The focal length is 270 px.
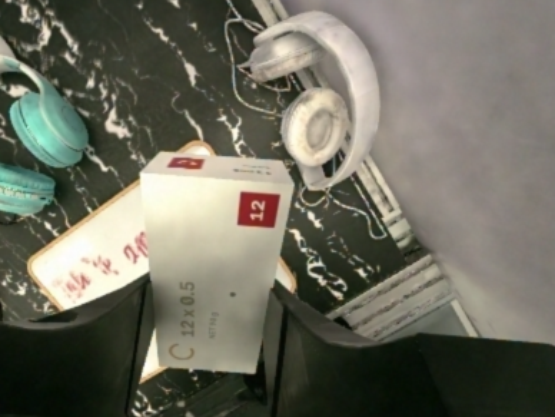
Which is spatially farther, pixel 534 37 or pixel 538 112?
pixel 538 112

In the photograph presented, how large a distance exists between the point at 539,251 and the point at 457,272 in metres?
0.173

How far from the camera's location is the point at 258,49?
34.3 cm

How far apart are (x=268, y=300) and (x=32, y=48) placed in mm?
466

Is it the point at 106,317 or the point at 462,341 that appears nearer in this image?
the point at 462,341

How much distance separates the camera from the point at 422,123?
305 mm

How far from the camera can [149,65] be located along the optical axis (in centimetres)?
36.9

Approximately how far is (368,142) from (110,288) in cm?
40.7

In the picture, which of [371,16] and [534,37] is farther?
[371,16]

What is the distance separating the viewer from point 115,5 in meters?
0.355

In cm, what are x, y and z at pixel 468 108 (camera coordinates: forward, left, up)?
(24.8, -12.9, 6.7)

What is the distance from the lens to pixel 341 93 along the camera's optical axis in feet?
1.361

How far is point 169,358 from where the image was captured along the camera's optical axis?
133mm

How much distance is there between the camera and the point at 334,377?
0.061 meters

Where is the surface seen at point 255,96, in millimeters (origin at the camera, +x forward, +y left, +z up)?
(401, 44, 145)

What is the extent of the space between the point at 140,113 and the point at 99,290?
275 millimetres

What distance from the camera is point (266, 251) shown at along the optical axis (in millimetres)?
113

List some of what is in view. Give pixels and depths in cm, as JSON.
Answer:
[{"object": "small white cardboard box", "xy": [189, 195], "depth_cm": 9.8}, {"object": "white headphones", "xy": [318, 131], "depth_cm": 37.4}]
